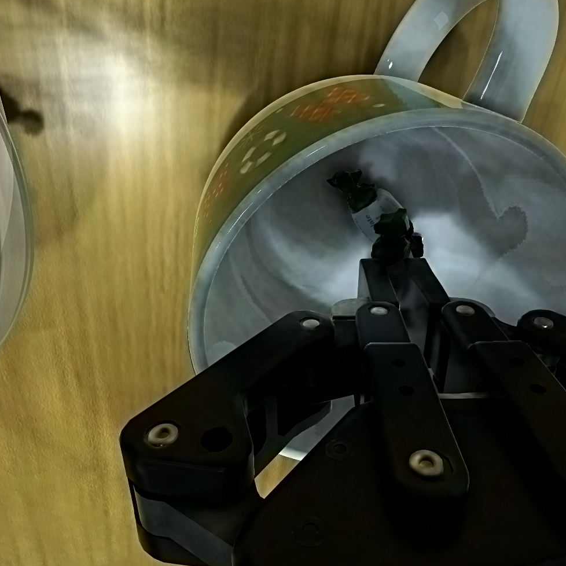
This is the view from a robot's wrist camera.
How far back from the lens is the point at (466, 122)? roughly 10.7 cm
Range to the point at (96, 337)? roughly 23.0 cm
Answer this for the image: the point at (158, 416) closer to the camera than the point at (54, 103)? yep
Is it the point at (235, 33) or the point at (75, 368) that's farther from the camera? the point at (75, 368)
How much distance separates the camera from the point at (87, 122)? roughly 18.1 cm
